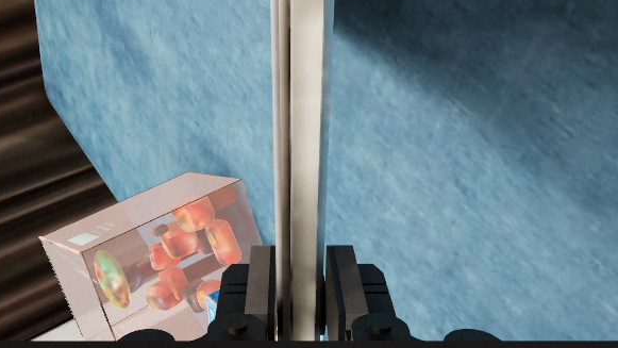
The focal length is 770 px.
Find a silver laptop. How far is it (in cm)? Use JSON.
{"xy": [294, 123], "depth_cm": 13.7}
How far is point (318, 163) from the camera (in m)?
0.14
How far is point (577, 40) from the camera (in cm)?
23.8
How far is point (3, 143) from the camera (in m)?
0.80
